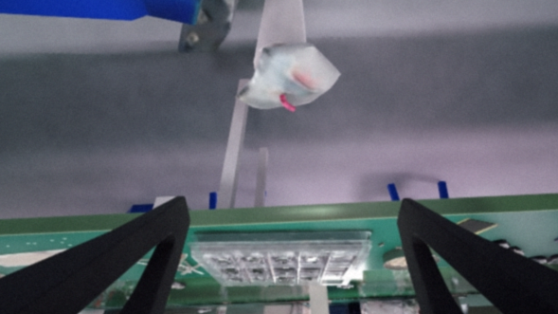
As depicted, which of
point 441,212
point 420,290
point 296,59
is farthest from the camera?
point 296,59

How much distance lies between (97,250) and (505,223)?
22.48 inches

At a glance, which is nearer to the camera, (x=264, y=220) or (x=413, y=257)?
(x=413, y=257)

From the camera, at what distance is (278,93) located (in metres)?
0.566

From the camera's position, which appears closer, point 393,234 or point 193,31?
point 393,234

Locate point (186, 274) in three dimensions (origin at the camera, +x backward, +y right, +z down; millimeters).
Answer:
(-715, -223, 288)

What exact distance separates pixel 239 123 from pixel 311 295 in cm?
59.5

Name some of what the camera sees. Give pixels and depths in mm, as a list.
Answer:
- plastic bag [303, 83]: 540 mm

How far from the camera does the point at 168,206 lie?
0.102 m

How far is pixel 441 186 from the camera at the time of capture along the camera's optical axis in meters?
1.704

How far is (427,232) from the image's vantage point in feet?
0.291

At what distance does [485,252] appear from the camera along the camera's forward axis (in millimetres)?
65

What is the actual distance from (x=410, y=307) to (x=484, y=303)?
459mm

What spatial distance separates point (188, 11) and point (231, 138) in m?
0.421

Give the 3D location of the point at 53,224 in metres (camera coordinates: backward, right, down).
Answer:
(-0.497, -0.367, 0.109)

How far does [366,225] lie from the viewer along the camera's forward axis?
0.448 meters

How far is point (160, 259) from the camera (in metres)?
0.103

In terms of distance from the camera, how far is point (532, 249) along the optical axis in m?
0.549
